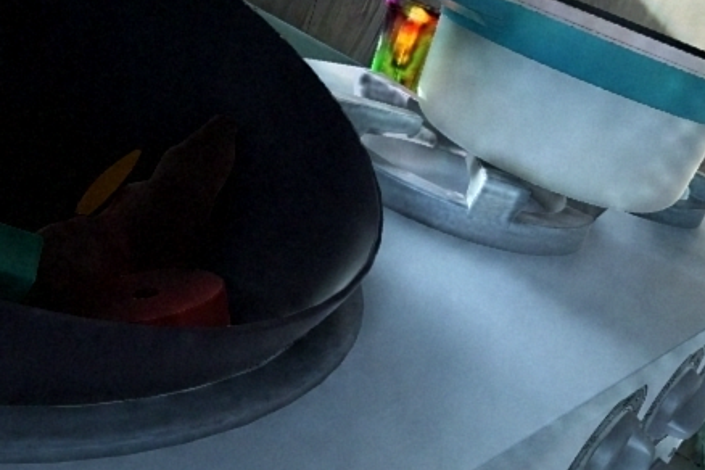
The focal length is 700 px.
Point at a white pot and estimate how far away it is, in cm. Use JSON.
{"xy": [549, 94], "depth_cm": 23.6}
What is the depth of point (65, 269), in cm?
16.8
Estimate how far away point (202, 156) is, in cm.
20.7
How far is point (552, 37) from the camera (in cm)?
23.0
